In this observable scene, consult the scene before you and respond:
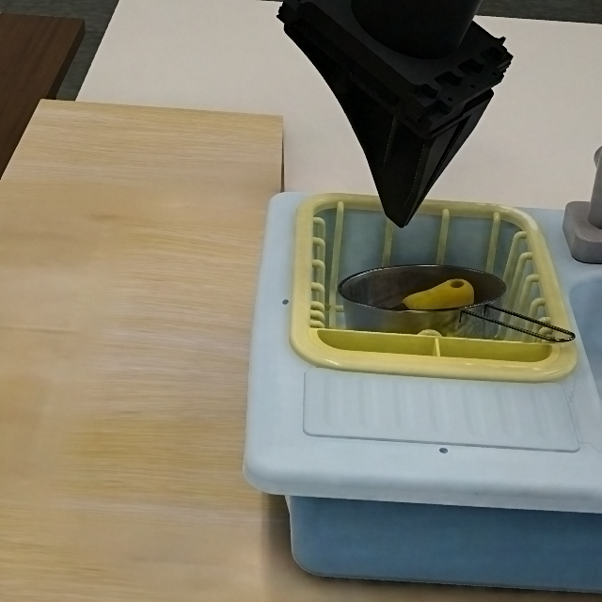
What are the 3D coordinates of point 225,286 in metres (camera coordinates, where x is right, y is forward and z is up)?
(-0.052, 0.872, 0.010)

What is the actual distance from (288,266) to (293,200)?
0.083 m

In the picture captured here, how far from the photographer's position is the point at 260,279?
71.5cm

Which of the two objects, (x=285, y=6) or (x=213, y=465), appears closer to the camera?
(x=285, y=6)

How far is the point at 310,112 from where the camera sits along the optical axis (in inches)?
46.20

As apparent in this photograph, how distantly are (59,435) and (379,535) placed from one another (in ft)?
0.676

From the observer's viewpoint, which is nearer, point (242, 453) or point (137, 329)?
point (242, 453)

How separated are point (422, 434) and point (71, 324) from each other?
0.309 metres

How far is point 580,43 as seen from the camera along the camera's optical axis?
4.551 feet

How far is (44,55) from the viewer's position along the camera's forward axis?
130.0cm

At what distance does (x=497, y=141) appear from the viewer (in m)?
1.145

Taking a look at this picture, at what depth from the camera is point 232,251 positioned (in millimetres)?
914

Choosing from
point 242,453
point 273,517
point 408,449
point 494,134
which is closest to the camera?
point 408,449

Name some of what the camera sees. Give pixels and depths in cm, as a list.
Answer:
- yellow dish rack [454, 356]: 66.3 cm

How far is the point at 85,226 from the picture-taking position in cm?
93.2

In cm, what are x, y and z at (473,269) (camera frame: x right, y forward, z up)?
(10.5, 77.4, 1.9)

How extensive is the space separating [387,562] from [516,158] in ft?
1.874

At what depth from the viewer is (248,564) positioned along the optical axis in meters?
0.640
